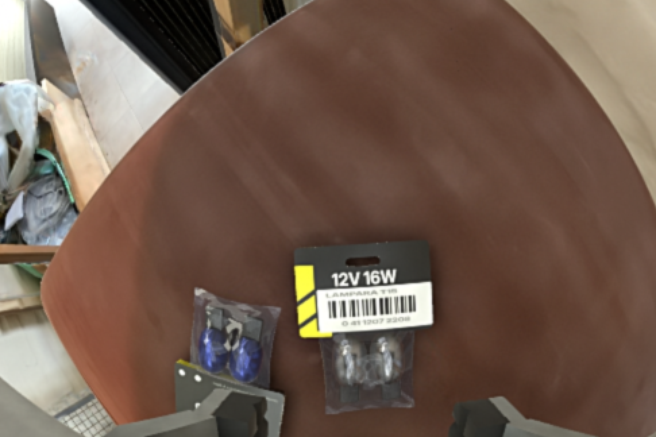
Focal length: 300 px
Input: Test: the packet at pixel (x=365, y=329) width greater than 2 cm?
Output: yes
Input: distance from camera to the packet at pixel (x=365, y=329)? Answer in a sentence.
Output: That's 12.5 cm.
